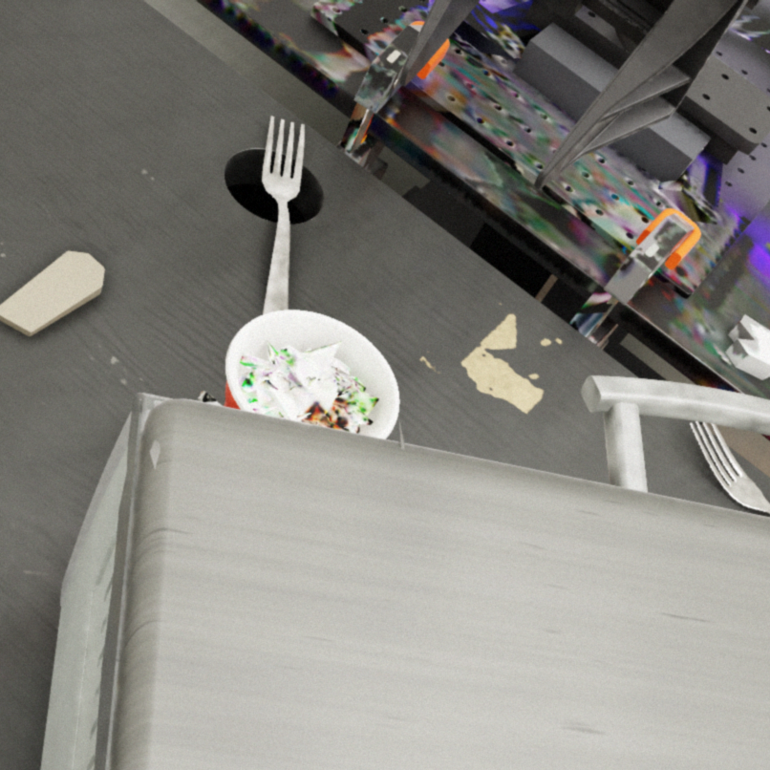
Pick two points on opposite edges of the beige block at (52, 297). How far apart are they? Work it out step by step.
True size ~ 2.7 cm
Opposite edges: (35, 276), (66, 314)
Apparent size = sqrt((66 - 35)**2 + (314 - 276)**2) = 49 px
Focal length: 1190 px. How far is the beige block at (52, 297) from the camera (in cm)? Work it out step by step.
Depth = focal length * true size / apparent size = 1190 * 2.7 / 49 = 65.6 cm
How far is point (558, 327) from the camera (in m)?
0.737
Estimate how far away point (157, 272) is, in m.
0.652
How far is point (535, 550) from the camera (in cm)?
35.3
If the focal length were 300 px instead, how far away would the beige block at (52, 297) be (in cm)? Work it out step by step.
Depth = focal length * true size / apparent size = 300 * 2.7 / 49 = 16.5 cm
